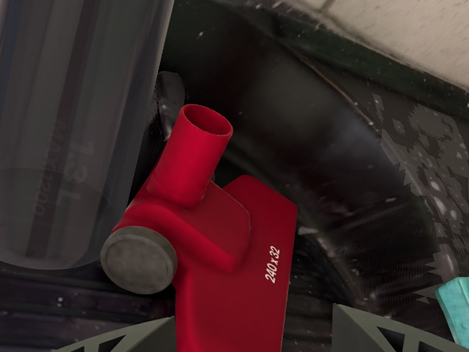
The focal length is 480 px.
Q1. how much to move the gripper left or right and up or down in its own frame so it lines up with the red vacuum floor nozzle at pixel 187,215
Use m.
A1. Left: 0.046 m; down: 0.028 m.

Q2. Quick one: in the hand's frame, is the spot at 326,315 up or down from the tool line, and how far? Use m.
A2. Down: 0.133 m.

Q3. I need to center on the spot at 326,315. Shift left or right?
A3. Right.

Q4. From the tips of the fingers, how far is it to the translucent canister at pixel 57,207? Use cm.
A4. 21.4 cm.

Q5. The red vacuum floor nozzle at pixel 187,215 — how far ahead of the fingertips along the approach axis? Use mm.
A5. 236 mm.

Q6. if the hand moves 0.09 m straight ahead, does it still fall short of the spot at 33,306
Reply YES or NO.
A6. YES.

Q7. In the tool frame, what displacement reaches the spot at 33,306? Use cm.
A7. Left: 13.7 cm; down: 7.1 cm; forward: 17.3 cm.

